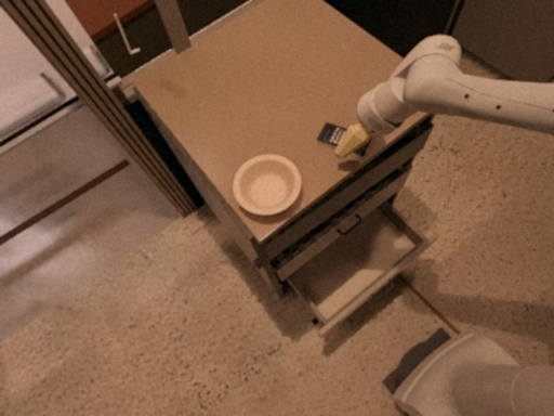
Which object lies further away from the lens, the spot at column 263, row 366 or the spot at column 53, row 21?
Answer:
spot at column 263, row 366
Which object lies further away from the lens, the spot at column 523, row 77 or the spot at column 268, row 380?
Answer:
spot at column 523, row 77
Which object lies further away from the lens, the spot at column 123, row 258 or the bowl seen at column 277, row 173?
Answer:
spot at column 123, row 258
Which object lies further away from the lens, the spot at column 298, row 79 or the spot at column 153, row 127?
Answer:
spot at column 153, row 127
